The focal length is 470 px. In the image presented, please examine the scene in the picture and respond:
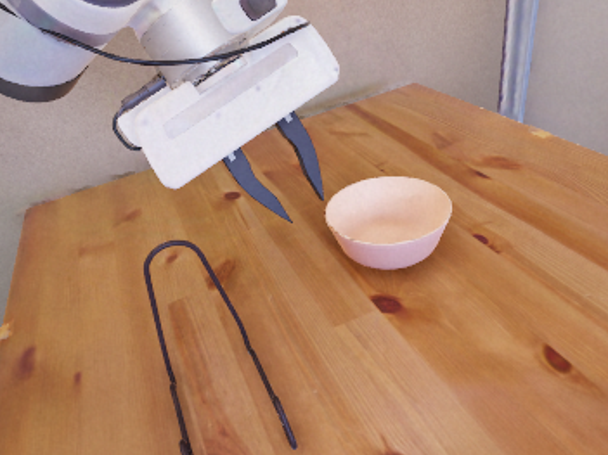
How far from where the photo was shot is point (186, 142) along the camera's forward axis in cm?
42.2

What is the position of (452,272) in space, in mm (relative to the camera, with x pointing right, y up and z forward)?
(146, -44, 479)

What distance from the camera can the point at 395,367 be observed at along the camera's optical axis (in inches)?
15.61

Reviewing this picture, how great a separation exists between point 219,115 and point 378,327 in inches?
9.53

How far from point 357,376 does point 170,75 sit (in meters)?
0.30

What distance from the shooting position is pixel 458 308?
0.44m

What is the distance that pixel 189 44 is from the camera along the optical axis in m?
0.38

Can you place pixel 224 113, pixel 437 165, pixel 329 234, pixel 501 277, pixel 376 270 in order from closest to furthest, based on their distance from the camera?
pixel 224 113 → pixel 501 277 → pixel 376 270 → pixel 329 234 → pixel 437 165

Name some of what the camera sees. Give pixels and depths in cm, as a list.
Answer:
- pink bowl (383, 239): 53.4 cm

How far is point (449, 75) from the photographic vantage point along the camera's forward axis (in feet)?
3.27

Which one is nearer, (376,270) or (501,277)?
(501,277)

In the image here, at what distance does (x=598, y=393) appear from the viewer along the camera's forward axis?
1.171 feet

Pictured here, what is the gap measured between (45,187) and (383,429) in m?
0.68

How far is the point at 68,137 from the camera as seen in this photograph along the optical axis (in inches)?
29.38

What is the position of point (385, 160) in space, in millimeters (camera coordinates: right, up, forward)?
(116, 98, 689)

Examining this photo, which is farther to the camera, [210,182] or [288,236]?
[210,182]

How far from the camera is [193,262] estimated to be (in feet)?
1.82

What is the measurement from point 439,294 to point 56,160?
0.64 meters
